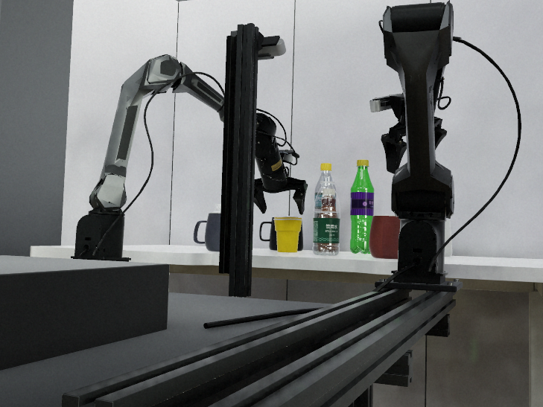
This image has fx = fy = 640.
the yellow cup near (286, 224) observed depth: 155cm
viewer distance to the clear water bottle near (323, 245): 139cm
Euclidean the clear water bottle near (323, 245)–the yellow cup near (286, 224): 18cm
